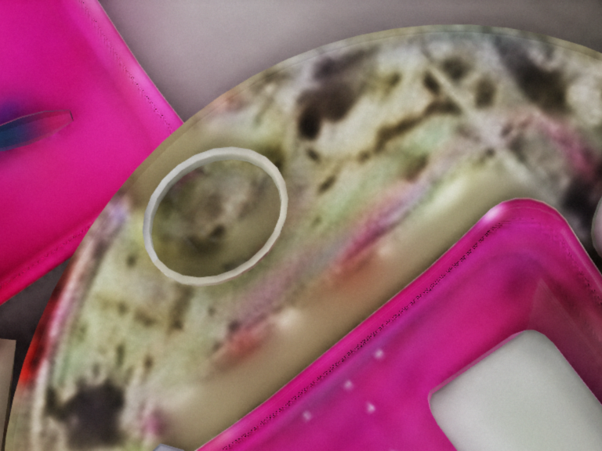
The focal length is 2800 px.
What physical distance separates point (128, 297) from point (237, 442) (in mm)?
50

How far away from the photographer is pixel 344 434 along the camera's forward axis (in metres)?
0.627

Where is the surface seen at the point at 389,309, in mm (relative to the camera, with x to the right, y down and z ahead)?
(19, 18, 606)

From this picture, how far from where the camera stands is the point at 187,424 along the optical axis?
63.4 cm

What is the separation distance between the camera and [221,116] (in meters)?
0.638

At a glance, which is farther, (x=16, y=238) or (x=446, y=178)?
(x=16, y=238)

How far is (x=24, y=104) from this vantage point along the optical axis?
2.246 feet

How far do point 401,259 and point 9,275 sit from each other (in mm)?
100

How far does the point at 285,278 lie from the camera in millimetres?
636

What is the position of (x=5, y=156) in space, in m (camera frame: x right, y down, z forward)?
(-0.072, -0.017, 0.684)

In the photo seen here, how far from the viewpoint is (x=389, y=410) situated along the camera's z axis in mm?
628

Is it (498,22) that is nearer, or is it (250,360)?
(250,360)

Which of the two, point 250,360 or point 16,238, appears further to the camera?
point 16,238

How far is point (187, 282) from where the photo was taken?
2.026ft

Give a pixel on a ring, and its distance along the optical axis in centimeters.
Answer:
(168, 181), 61.9 centimeters

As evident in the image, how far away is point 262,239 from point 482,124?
0.186ft

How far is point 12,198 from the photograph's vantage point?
683mm

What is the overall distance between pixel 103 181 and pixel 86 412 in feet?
0.241
